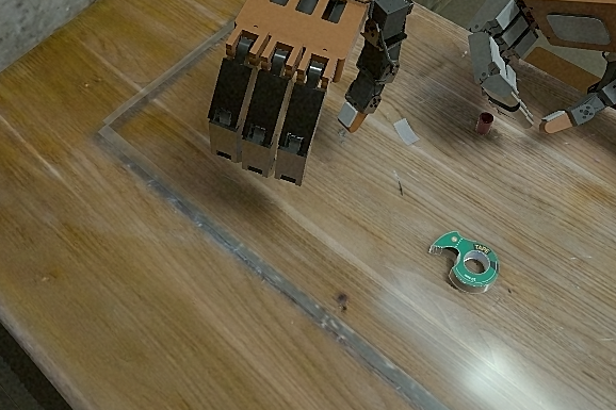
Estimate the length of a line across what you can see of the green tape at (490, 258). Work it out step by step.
Real size ≈ 7.9 cm
Opposite edges: (442, 236), (492, 286)
Apparent size = sqrt((492 - 442)^2 + (286 - 236)^2) = 71 px
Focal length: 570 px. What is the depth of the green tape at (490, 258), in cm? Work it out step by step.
Distance from the camera = focal length * real size / apparent size = 570 * 7.9 / 71 = 63.4 cm
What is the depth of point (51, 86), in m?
0.88
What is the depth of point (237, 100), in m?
0.56
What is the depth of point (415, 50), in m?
0.85
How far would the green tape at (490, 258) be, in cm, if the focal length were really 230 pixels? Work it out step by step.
Distance from the camera = focal length * real size / apparent size = 230 * 7.9 / 71 = 25.6 cm
